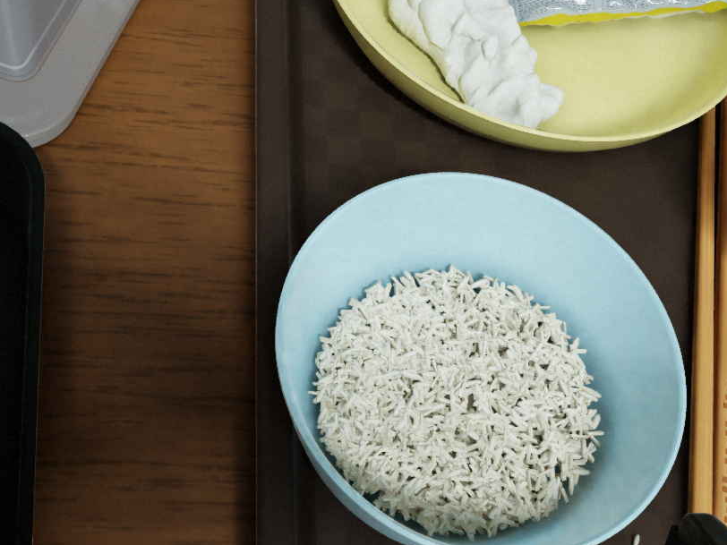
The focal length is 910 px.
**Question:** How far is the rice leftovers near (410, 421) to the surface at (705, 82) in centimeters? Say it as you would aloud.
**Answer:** twenty centimetres

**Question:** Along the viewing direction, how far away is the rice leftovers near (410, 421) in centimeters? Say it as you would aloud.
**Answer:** twenty-eight centimetres

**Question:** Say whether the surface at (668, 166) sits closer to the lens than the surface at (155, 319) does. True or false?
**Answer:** false

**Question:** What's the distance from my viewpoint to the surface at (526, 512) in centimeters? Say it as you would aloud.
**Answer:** twenty-seven centimetres

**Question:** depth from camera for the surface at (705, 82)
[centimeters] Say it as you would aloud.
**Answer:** thirty-eight centimetres

